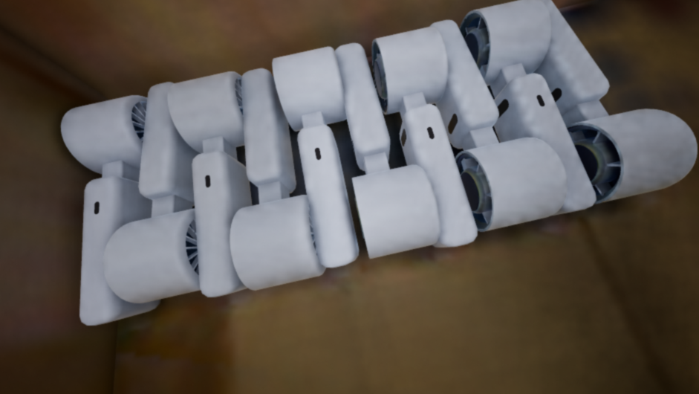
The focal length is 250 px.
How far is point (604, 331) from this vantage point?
16.5cm

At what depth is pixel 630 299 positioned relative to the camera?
16.8 centimetres

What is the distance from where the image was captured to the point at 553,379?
6.35 inches

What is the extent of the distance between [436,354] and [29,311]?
25.1 cm

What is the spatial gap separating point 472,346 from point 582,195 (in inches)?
4.80

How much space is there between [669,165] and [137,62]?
0.373m

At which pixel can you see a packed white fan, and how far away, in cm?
(323, 100), 18.4 cm

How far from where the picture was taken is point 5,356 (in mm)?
141

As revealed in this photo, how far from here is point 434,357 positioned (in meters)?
0.172

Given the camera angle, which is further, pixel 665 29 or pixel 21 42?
pixel 665 29

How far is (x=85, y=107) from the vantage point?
0.630 feet

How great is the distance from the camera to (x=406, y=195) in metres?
0.146

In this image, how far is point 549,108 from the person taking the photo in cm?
16.3

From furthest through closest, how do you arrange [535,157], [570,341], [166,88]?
[166,88] > [570,341] > [535,157]

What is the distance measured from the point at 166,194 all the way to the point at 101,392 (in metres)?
0.144

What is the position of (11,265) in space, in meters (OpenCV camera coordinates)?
(-0.192, 0.038, 0.149)

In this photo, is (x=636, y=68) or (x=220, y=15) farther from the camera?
(x=636, y=68)

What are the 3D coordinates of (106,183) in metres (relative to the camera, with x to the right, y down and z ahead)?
(-0.170, -0.009, 0.182)
